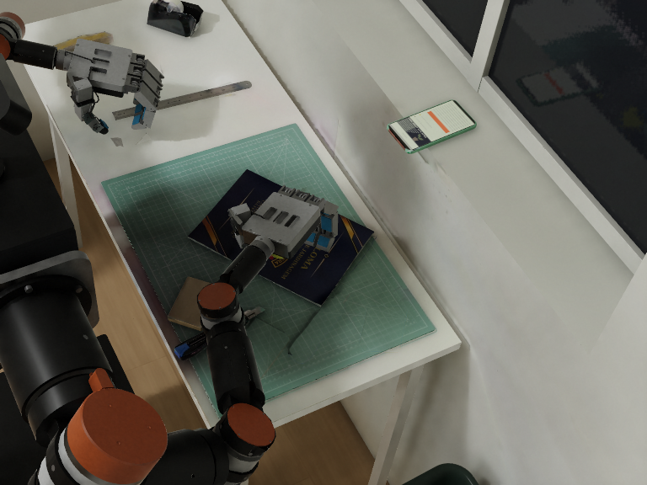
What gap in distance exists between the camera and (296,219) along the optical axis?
181.9 cm

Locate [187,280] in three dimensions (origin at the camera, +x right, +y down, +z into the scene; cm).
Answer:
(-26.4, 7.4, 194.2)

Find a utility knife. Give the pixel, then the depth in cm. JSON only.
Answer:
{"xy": [195, 348], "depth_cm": 184.6}

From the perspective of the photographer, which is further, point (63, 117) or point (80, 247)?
point (80, 247)

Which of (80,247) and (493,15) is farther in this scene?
(80,247)

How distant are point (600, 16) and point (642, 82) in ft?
0.423

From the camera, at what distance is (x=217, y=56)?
2372mm

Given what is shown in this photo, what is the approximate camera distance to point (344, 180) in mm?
2164

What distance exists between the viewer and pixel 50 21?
2396mm

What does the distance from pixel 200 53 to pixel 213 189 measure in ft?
1.420

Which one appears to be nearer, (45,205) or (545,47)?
(45,205)

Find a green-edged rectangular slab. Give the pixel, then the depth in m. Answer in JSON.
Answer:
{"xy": [451, 114], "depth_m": 1.893}

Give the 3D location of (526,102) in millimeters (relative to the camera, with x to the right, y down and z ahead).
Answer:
(373, -258, 1844)

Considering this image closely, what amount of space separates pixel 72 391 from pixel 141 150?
3.111 ft

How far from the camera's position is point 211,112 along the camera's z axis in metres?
2.256

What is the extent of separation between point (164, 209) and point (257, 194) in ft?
0.640

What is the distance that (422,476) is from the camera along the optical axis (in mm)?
2001

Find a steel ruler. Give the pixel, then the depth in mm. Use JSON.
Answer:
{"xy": [203, 95], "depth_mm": 2284}

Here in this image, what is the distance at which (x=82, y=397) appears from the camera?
1.305m

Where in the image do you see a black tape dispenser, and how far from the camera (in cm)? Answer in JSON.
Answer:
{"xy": [184, 27], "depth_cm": 238.0}

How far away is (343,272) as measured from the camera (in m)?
1.991
